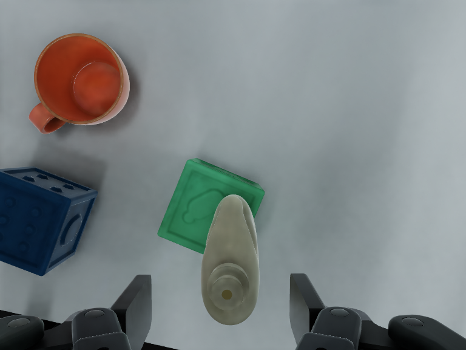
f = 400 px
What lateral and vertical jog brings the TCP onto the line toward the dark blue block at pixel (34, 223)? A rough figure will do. 12 centimeters left and 1 centimeter up.
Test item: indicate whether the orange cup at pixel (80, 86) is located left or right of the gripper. It's left for the orange cup at pixel (80, 86).
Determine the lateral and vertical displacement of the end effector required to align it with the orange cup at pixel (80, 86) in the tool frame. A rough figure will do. To center the orange cup at pixel (80, 86) on the tool axis, the gripper moves 11 centimeters left and 10 centimeters up.
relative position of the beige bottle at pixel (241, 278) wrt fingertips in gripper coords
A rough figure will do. 1 centimeter right, 0 centimeters up and 1 centimeter forward, gripper frame.
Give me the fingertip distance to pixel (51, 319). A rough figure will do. 21 centimeters away.
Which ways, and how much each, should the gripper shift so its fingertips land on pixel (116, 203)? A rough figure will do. 9 centimeters left, 2 centimeters up and 15 centimeters forward.
